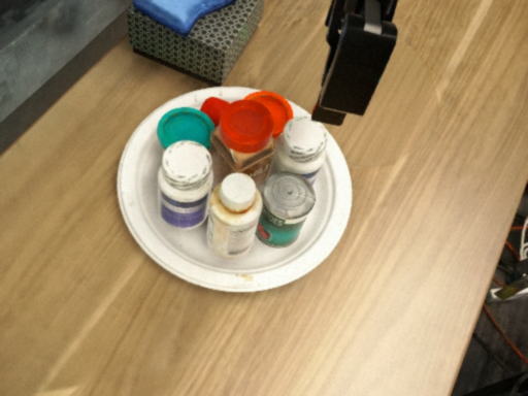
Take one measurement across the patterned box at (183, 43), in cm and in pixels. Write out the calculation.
Real size: about 12.3 cm
Opposite edges: (130, 45), (247, 41)
Size in pixels = sqrt((247 - 130)^2 + (45 - 41)^2) = 117 px
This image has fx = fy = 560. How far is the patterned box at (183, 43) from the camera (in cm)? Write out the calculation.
Distance from the camera = focal length * real size / size in pixels = 560 * 12.3 / 117 = 58.9 cm
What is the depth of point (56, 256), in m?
0.476
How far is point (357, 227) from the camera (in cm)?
53.3
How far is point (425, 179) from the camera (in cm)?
57.2
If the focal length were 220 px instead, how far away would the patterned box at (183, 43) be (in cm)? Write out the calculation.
Distance from the camera = focal length * real size / size in pixels = 220 * 12.3 / 117 = 23.1 cm
